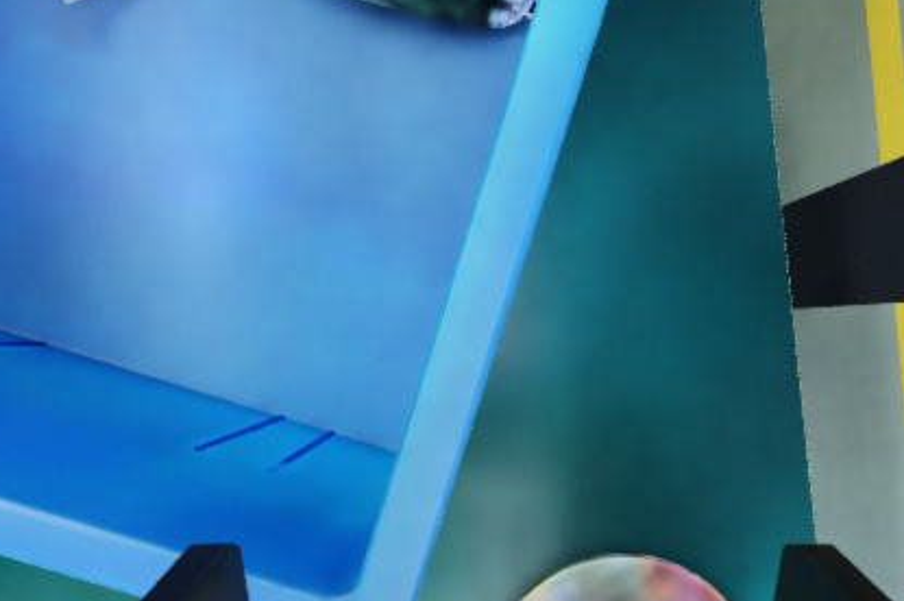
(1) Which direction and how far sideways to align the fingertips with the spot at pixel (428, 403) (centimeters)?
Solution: About 1.9 cm to the left.
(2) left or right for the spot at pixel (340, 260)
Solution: Going by the photo, left.
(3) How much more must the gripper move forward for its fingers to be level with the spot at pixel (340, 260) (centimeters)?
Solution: 20.9 cm along the approach axis.
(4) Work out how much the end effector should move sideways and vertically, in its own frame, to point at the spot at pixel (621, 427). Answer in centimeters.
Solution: To center the spot at pixel (621, 427) on the tool axis, the gripper moves 7.5 cm to the right and 6.4 cm down.
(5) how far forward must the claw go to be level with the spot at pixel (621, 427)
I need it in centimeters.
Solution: That'd be 19.6 cm.
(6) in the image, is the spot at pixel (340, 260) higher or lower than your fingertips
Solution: In the image, the spot at pixel (340, 260) appears higher than the fingertips.
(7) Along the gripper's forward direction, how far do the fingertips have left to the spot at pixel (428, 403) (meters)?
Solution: The spot at pixel (428, 403): 0.038 m.
